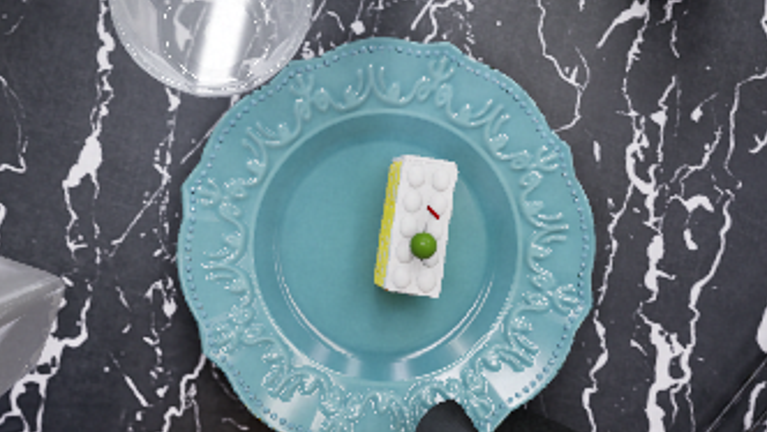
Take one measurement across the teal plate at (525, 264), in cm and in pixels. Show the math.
Real size ≈ 20.2 cm
Edges: (194, 314), (579, 182)
Apparent size = √((579 - 194)² + (314 - 182)²) = 407 px
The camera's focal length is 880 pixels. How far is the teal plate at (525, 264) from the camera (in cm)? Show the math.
Distance from the camera = focal length × real size / apparent size = 880 × 20.2 / 407 = 43.7 cm
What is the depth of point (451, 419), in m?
0.419
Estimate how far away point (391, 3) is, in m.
0.463
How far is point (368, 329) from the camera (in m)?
0.447
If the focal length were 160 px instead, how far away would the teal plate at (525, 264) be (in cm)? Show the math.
Distance from the camera = focal length × real size / apparent size = 160 × 20.2 / 407 = 7.9 cm
